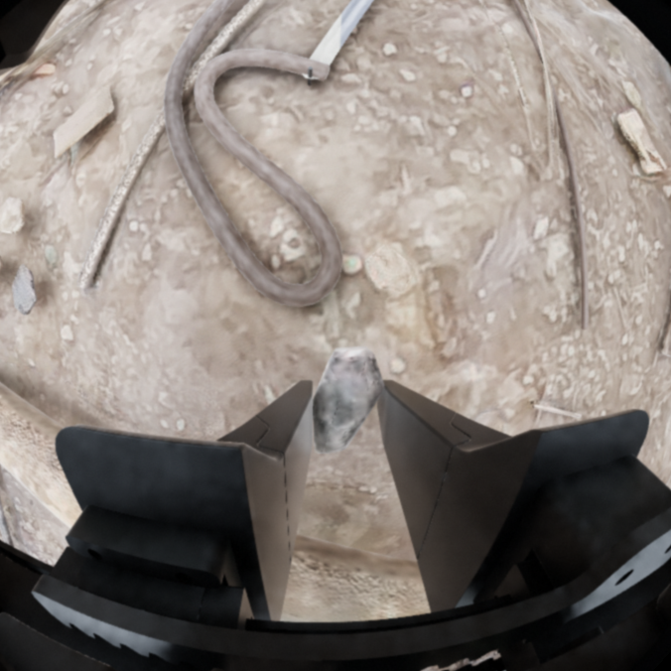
the blue grey stone located at (21,294) alignment move from the gripper's centerline	Left by 0.200 m / up by 0.025 m.
the tan stone located at (12,220) up/down from approach axis (gripper frame)	Up by 0.075 m.
fingertip offset to the flat beige rectangular block	Left by 0.169 m / up by 0.123 m / forward by 0.082 m.
the looped grey rod located at (348,19) distance (gripper tips)	0.210 m.
left or right from the jaws to the thin brown rod located at (579,208)	Right.
the tan stone located at (12,220) side relative to gripper (left/right)	Left.
gripper line to the thin brown rod located at (579,208), vertical (wrist cam)	Up by 0.077 m.
